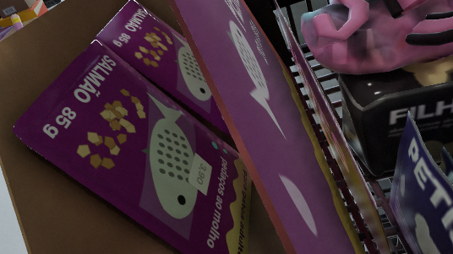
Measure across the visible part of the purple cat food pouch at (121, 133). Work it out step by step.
Physical size ≈ 13.7 cm
Opposite edges: (50, 84), (248, 222)
Size in the image = √((248 - 50)² + (222 - 84)²) = 241 px
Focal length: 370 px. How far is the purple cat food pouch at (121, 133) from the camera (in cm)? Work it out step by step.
Distance = focal length · physical size / size in the image = 370 · 13.7 / 241 = 21.0 cm
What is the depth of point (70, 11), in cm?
26.1
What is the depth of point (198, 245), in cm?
18.2
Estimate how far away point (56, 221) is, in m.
0.147
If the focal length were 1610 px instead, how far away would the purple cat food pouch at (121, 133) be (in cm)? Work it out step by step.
Distance = focal length · physical size / size in the image = 1610 · 13.7 / 241 = 91.5 cm
